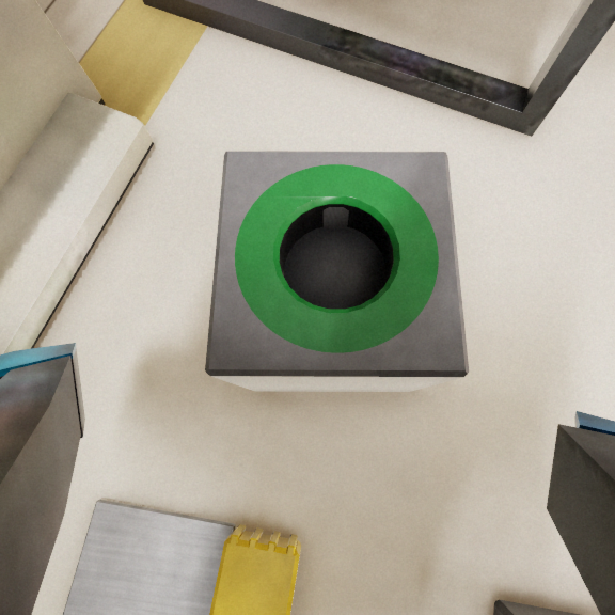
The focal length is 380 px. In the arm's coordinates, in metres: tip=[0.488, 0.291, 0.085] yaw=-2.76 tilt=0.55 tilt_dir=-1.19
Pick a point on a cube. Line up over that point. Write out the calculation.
Cube: pixel (321, 294)
Going straight down, the gripper lands at: (324, 426)
Gap right in the picture ≈ -0.001 m
Gap up in the picture ≈ 0.041 m
Picture right, in the arm's axes = (cos(yaw), sin(yaw)) = (cos(-2.76), sin(-2.76)) = (-0.928, -0.372)
Picture up, in the arm's axes = (-sin(yaw), cos(yaw)) = (0.372, -0.928)
Move = gap right × picture right + gap up × picture up = -0.001 × (-0.928, -0.372) + 0.041 × (0.372, -0.928) = (0.016, -0.038) m
New position = tip + move = (0.488, 0.291) + (0.016, -0.038) = (0.504, 0.253) m
Distance to move = √(0.016² + (-0.038)²) = 0.041 m
Lined up before moving (within 0.02 m)? 0.041 ≥ 0.02, so no
